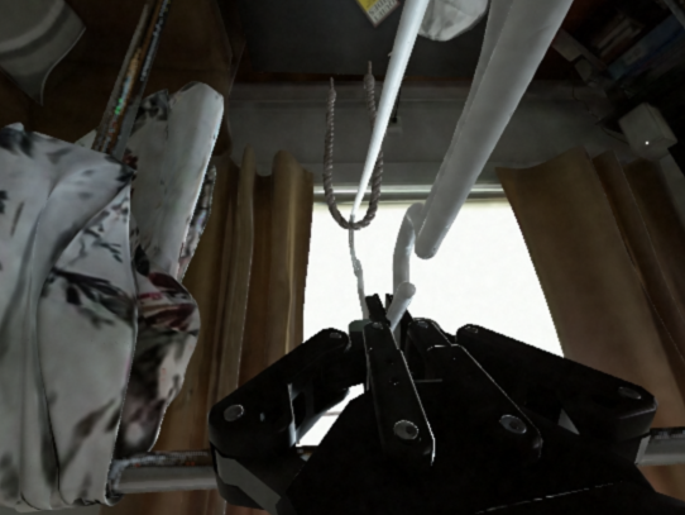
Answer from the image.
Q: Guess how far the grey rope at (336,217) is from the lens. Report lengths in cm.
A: It's 37.1 cm away.
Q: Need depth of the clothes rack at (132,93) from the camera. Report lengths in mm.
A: Roughly 304 mm.
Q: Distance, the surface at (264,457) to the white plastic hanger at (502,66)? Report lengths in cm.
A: I get 9.5 cm.
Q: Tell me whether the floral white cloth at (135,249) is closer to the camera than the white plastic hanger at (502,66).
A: no
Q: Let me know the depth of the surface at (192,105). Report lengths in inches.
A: Its depth is about 12.4 in.
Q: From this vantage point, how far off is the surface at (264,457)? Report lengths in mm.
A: It's about 76 mm away.
